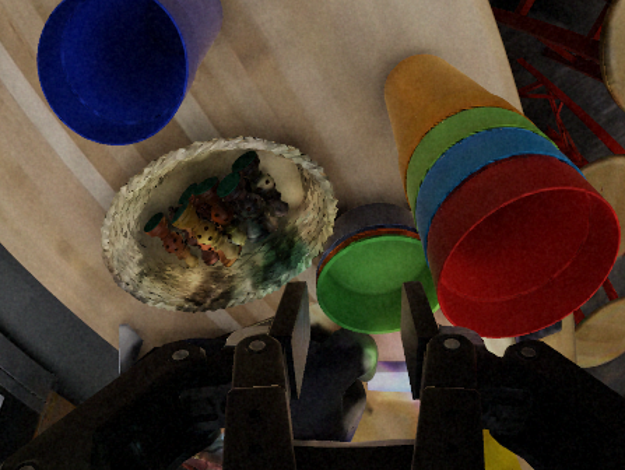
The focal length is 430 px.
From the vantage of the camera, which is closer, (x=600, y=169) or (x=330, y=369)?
(x=330, y=369)

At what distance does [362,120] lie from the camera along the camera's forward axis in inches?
14.55

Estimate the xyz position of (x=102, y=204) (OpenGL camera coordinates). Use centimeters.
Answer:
(-22.1, 3.1, -42.1)

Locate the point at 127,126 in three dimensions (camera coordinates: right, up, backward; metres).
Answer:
(-0.109, 0.063, -0.234)

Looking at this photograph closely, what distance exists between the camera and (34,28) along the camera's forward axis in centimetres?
30.4

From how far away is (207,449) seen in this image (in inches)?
17.51

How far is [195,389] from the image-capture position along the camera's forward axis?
0.096m

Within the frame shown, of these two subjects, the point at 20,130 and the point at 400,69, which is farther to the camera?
the point at 20,130

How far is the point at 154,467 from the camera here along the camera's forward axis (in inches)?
3.40

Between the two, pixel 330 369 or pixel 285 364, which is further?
pixel 330 369

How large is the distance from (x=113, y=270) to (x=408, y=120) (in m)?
0.332

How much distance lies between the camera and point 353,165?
0.398 m

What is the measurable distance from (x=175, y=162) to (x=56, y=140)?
0.135 m

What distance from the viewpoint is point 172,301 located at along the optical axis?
456 millimetres

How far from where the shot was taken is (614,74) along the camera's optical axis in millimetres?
616

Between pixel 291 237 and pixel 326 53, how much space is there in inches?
7.20

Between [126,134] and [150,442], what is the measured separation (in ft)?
0.611
